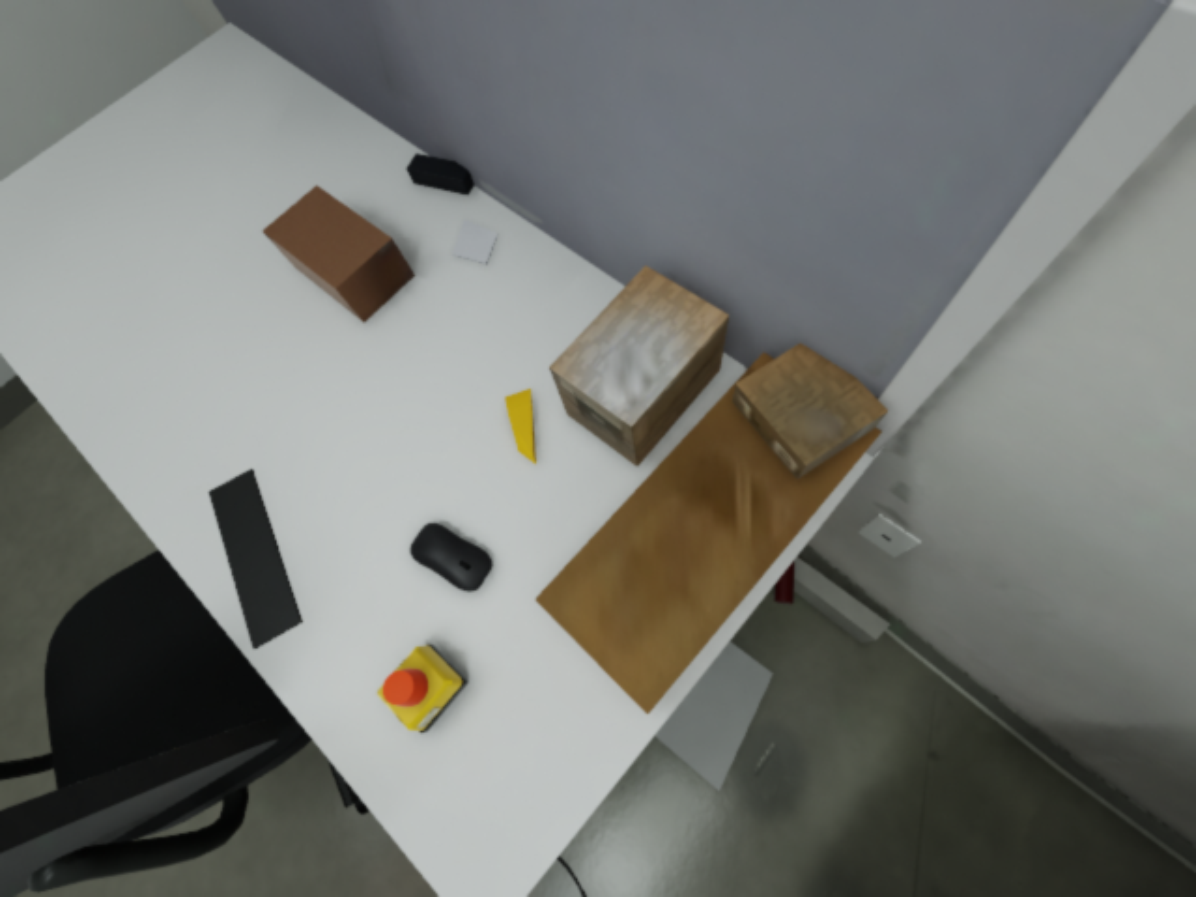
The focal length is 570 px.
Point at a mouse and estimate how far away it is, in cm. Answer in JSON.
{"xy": [434, 537], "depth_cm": 77.5}
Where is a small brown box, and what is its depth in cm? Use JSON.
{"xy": [776, 395], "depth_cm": 68.8}
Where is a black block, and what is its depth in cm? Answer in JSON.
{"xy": [455, 178], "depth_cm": 101.7}
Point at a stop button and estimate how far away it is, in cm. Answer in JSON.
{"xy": [436, 677], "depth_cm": 67.8}
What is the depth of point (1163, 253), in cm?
39.6
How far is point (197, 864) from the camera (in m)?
1.30
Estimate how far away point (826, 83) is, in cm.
44.1
